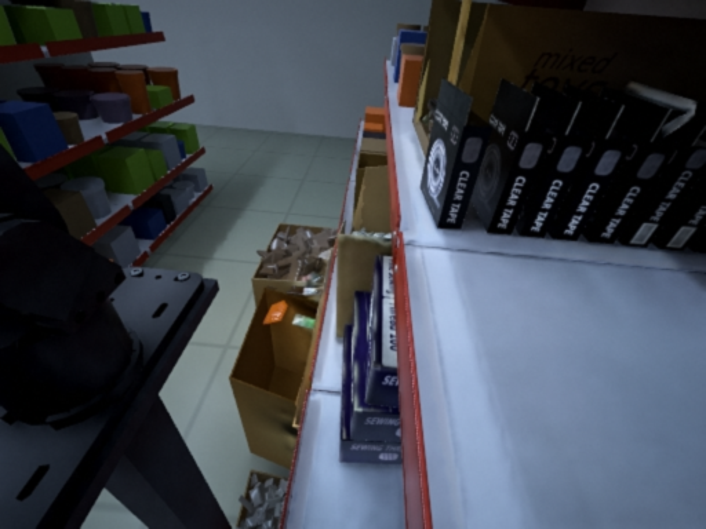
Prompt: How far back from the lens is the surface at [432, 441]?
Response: Roughly 0.201 m from the viewpoint.

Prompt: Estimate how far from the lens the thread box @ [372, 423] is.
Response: I'd estimate 0.402 m.

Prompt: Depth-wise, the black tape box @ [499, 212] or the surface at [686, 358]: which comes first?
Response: That's the surface at [686, 358].

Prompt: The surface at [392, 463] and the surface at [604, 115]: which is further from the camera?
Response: The farther one is the surface at [392, 463].

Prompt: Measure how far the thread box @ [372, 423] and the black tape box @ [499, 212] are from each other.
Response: Close to 0.296 m.

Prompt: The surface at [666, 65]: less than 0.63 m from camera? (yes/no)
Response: Yes.

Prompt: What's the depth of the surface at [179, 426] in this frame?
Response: The surface at [179, 426] sits about 1.161 m away.

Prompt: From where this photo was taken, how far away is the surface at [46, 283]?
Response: Close to 0.120 m.

